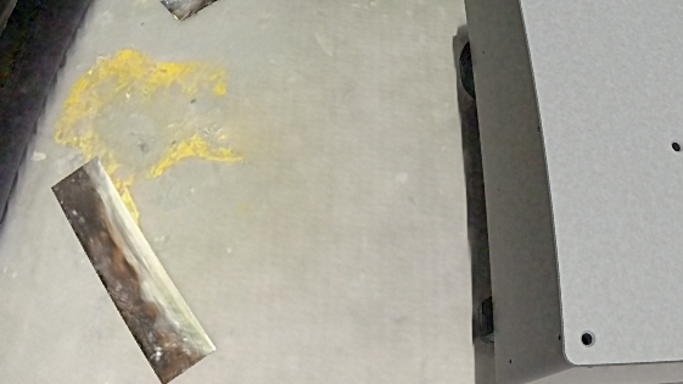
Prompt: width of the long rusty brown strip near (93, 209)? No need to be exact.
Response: In reality, the long rusty brown strip near (93, 209) is 9 cm wide.

